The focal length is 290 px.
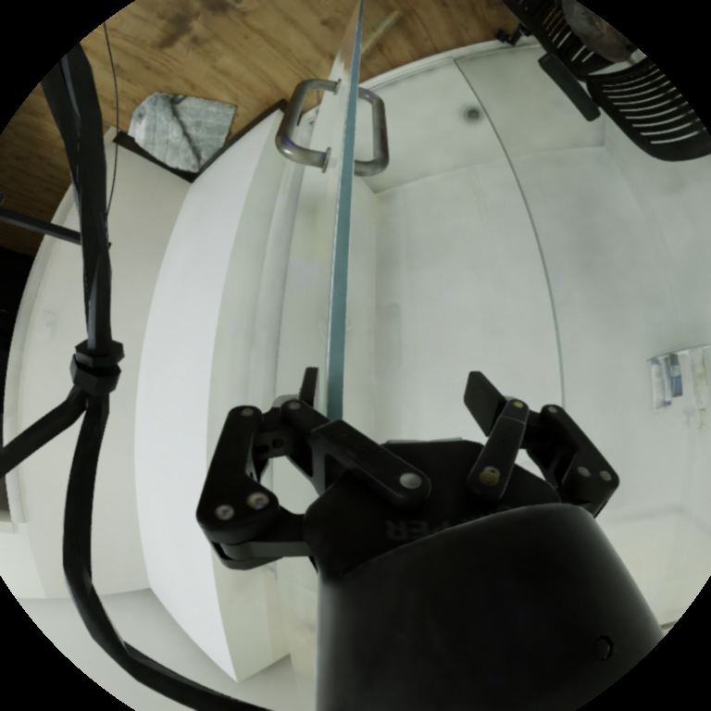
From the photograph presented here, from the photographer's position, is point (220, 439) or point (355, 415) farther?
point (355, 415)

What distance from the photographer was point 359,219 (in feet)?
4.864

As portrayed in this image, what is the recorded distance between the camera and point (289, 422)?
10.5 cm

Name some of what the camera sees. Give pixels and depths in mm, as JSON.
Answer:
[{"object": "grey mat", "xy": [190, 122], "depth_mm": 993}, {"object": "glass shower door", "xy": [326, 307], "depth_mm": 159}]

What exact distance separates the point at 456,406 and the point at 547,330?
20.65 inches

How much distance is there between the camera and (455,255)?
1.325 m

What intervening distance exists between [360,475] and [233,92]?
5.337 ft

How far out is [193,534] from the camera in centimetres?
65.3

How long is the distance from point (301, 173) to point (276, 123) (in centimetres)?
27.5

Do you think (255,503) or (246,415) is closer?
(255,503)

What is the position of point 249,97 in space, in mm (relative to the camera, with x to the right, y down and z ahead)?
(-512, -1245, 927)

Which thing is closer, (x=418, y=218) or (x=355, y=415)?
(x=355, y=415)

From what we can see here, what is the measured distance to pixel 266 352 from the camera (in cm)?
87.5

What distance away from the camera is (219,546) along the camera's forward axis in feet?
0.219

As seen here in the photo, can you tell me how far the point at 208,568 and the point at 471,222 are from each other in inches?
71.03

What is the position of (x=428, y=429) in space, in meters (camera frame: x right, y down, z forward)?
(0.329, 0.333, 1.246)

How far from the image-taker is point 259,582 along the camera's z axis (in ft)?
2.296

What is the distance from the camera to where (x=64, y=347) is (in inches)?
31.23
